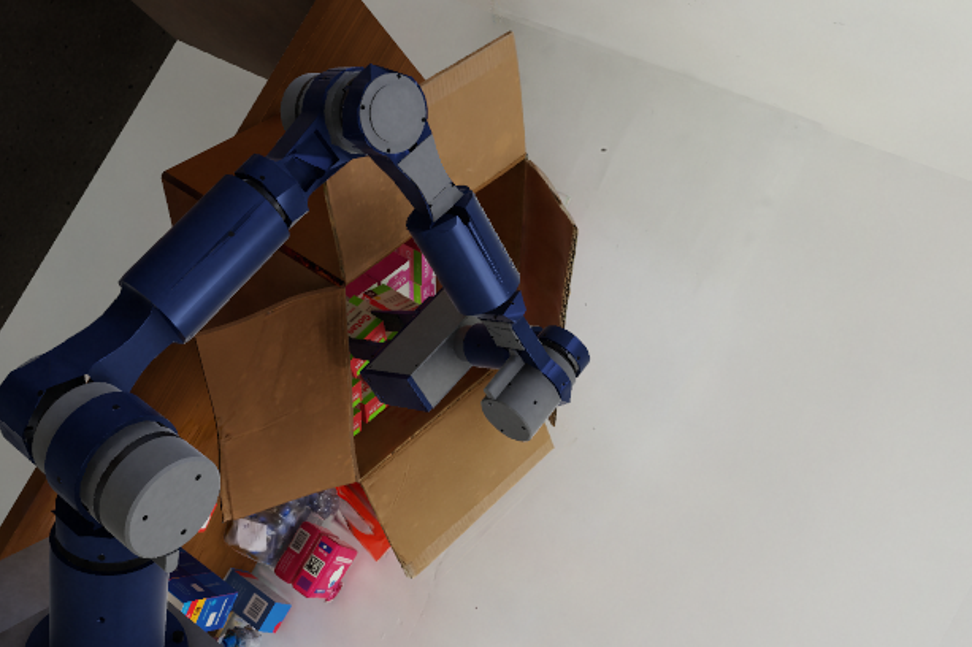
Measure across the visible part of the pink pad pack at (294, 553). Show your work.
True span: about 9.9 cm
Edge pixels: (274, 573), (323, 528)
Span in pixels = sqrt((323 - 274)^2 + (573 - 528)^2) = 67 px
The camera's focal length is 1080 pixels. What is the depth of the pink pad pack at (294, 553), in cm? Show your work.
Depth = focal length * true span / span in pixels = 1080 * 9.9 / 67 = 159.6 cm
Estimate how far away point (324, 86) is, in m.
0.81
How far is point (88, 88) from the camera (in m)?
2.02
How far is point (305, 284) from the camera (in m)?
1.12
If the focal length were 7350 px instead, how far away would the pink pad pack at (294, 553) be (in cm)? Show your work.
Depth = focal length * true span / span in pixels = 7350 * 9.9 / 67 = 1086.0 cm
